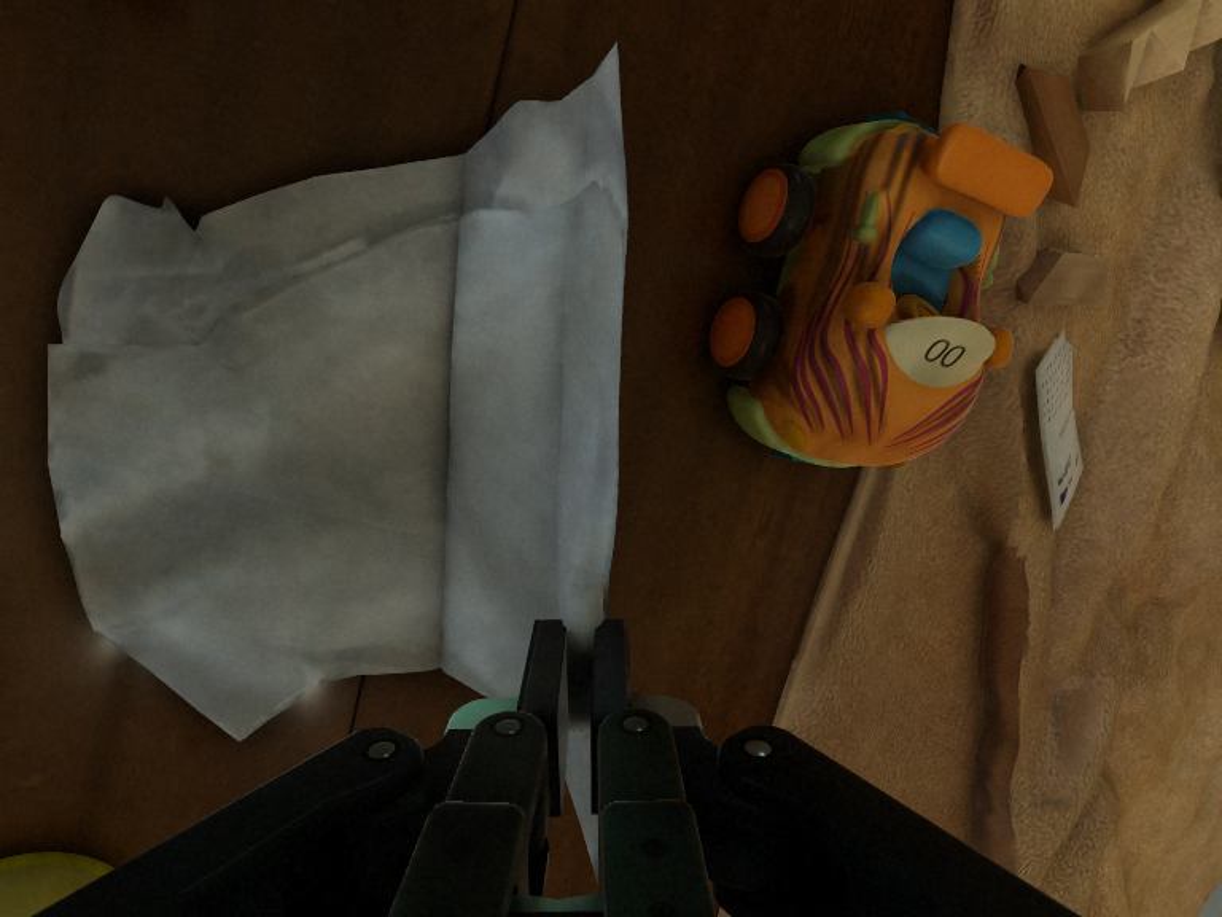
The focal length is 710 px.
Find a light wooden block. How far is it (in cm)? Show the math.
Position in the image: (1135, 56)
Edge pixels: (1129, 22), (1166, 76)
Size in pixels = √((1166 − 1129)² + (76 − 22)²) = 65 px
Physical size ≈ 2.8 cm
Depth = focal length × physical size / size in pixels = 710 × 2.8 / 65 = 30.6 cm
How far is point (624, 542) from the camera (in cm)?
27.1
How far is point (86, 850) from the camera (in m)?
0.217
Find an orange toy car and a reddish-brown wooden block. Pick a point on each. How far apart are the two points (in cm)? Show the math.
Orange toy car: pixel (933, 223), depth ≈ 22.7 cm
Reddish-brown wooden block: pixel (1038, 96), depth ≈ 27.8 cm
Offset across the image ≈ 9.2 cm
Depth offset = 27.8 − 22.7 = 5.1 cm
Distance = √(offset across the image² + depth offset²) = √(9.2² + 5.1²) = 10.5 cm
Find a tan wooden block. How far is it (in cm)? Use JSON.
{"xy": [1035, 285], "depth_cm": 29.0}
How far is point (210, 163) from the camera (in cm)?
18.7
